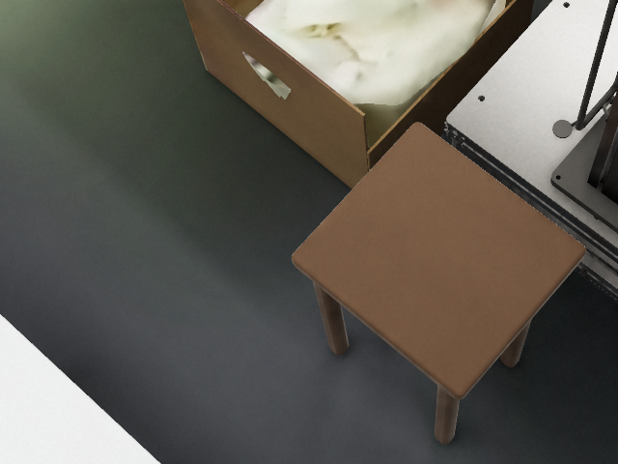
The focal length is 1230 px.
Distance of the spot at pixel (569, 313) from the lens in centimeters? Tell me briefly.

Looks like 208cm.

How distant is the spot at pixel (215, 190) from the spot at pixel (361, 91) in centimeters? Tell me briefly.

~38cm

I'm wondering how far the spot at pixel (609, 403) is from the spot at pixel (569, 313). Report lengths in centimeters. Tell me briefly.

Roughly 16cm.

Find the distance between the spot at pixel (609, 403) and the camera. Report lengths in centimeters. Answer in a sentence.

The spot at pixel (609, 403) sits about 202cm away.

